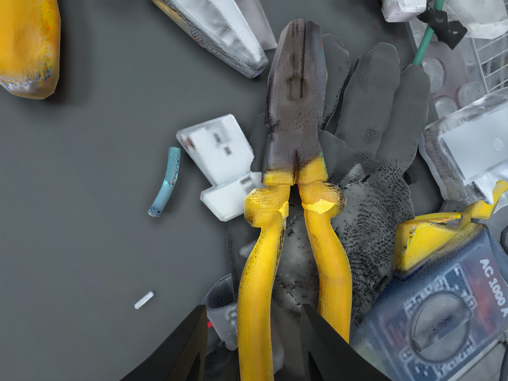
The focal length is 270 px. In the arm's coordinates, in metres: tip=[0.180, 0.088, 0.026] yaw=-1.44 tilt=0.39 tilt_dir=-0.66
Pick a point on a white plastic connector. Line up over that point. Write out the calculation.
White plastic connector: pixel (207, 141)
Spot straight below the gripper: (240, 292)
Error right in the image: about -0.011 m
Error up in the image: about 0.068 m
Image right, in the arm's axes = (cos(yaw), sin(yaw)) = (cos(-1.44), sin(-1.44)) = (0.130, -0.991)
Image up, in the arm's axes = (-sin(yaw), cos(yaw)) = (0.991, 0.130)
Move = error right * image right + error up * image up = -0.011 * (0.130, -0.991) + 0.068 * (0.991, 0.130) = (0.066, 0.020) m
Goal = tip + move = (0.180, 0.088) + (0.066, 0.020) = (0.246, 0.108) m
Length of the move = sqrt(0.066^2 + 0.020^2) = 0.069 m
Lined up before the move (within 0.02 m)? 0.069 >= 0.02, so no
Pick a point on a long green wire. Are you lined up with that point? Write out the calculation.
Long green wire: pixel (439, 27)
Spot straight below the gripper: (240, 292)
Error right in the image: about 0.129 m
Error up in the image: about 0.140 m
Image right, in the arm's axes = (cos(yaw), sin(yaw)) = (cos(-1.44), sin(-1.44)) = (0.130, -0.991)
Image up, in the arm's axes = (-sin(yaw), cos(yaw)) = (0.991, 0.130)
Move = error right * image right + error up * image up = 0.129 * (0.130, -0.991) + 0.140 * (0.991, 0.130) = (0.156, -0.110) m
Goal = tip + move = (0.180, 0.088) + (0.156, -0.110) = (0.336, -0.022) m
Length of the move = sqrt(0.156^2 + (-0.110)^2) = 0.191 m
Lined up (within 0.02 m)? 0.191 >= 0.02, so no
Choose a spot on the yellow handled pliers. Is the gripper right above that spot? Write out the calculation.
Yellow handled pliers: pixel (290, 83)
Spot straight below the gripper: (240, 292)
Error right in the image: about 0.025 m
Error up in the image: about 0.093 m
Image right, in the arm's axes = (cos(yaw), sin(yaw)) = (cos(-1.44), sin(-1.44)) = (0.130, -0.991)
Image up, in the arm's axes = (-sin(yaw), cos(yaw)) = (0.991, 0.130)
Move = error right * image right + error up * image up = 0.025 * (0.130, -0.991) + 0.093 * (0.991, 0.130) = (0.095, -0.013) m
Goal = tip + move = (0.180, 0.088) + (0.095, -0.013) = (0.275, 0.075) m
Length of the move = sqrt(0.095^2 + (-0.013)^2) = 0.096 m
Lined up (within 0.02 m)? 0.096 >= 0.02, so no
